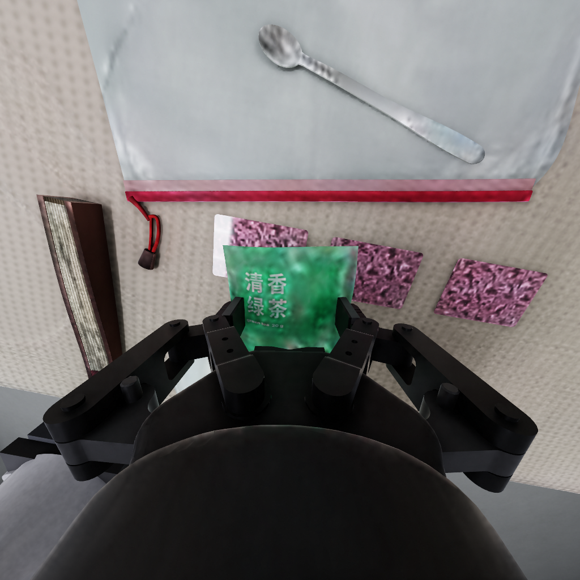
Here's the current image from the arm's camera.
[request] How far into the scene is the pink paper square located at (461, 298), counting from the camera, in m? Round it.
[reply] Estimated at 0.20m.
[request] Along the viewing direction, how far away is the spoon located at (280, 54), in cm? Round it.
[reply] Somewhere near 14cm.
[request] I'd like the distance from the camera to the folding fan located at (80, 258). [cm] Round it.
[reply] Estimated at 18cm.
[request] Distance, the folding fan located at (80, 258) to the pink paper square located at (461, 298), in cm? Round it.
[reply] About 36cm.
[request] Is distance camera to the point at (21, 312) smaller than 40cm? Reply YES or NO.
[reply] YES.
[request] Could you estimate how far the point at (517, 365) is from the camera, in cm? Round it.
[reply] It's 22cm away.
